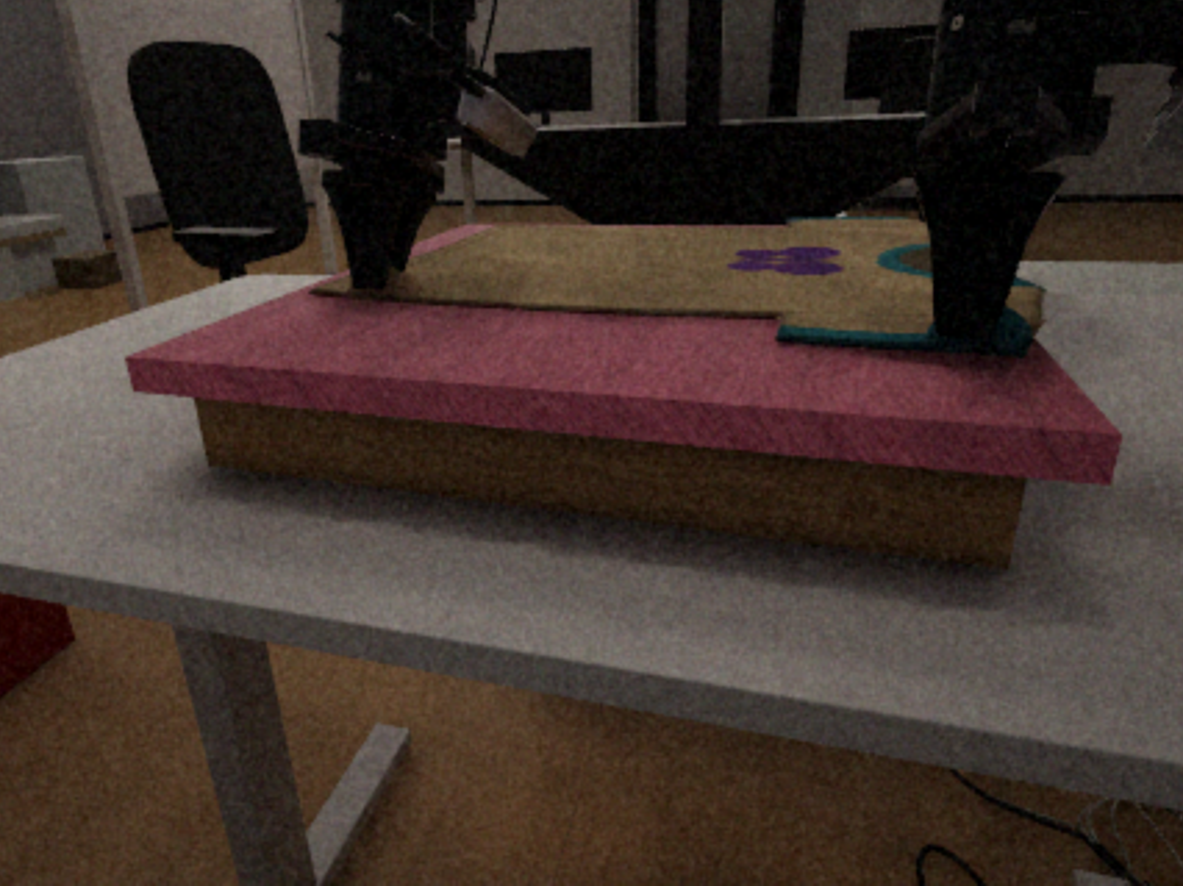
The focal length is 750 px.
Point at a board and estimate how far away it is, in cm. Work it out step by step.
Pixel: (592, 384)
Edges: (128, 364), (1116, 464)
Apparent size = √((1116 - 128)² + (464 - 364)²) = 993 px
Real size ≈ 44.3 cm
Depth = focal length × real size / apparent size = 750 × 44.3 / 993 = 33.5 cm
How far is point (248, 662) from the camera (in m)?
0.785
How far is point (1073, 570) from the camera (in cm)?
31.1
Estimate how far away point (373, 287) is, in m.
0.482
